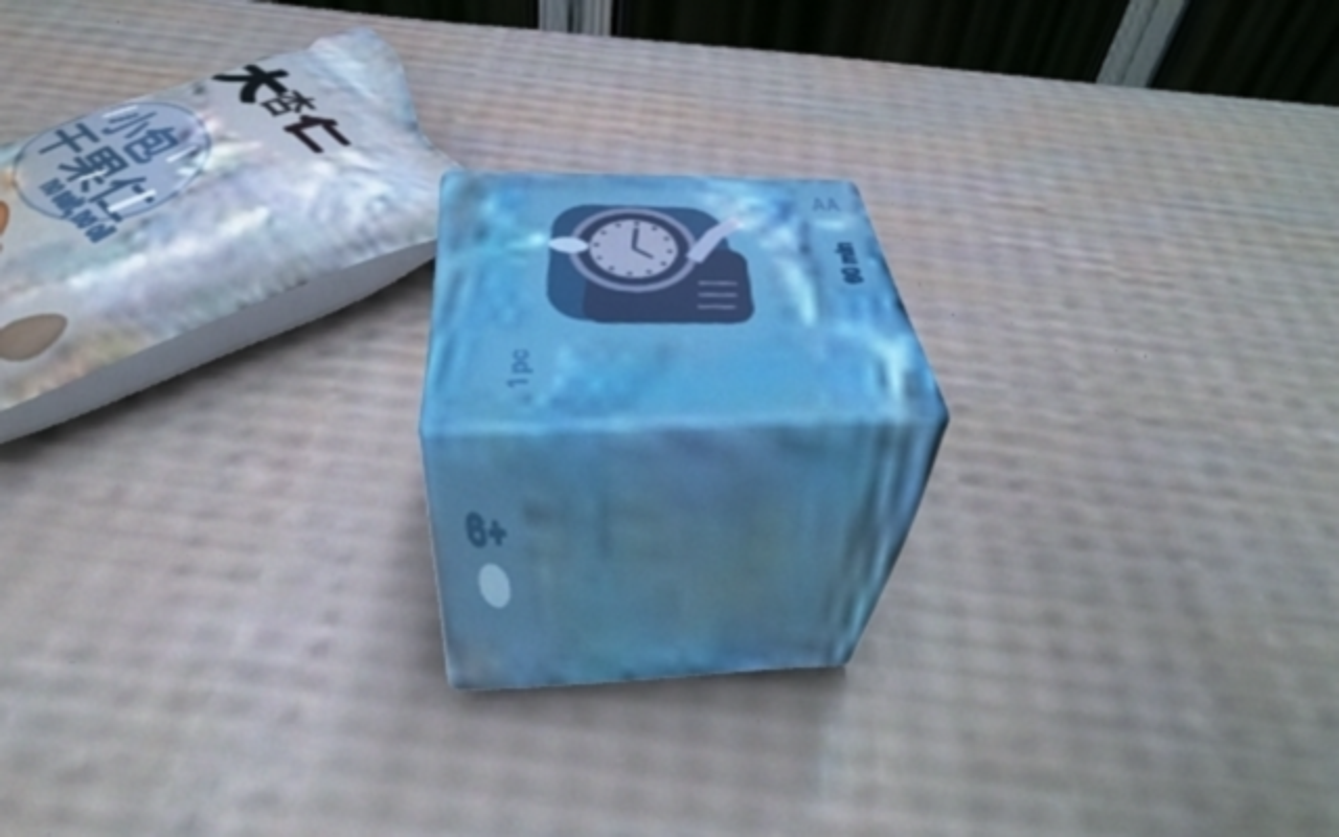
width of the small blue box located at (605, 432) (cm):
8.4
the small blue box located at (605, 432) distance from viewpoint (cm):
16.0
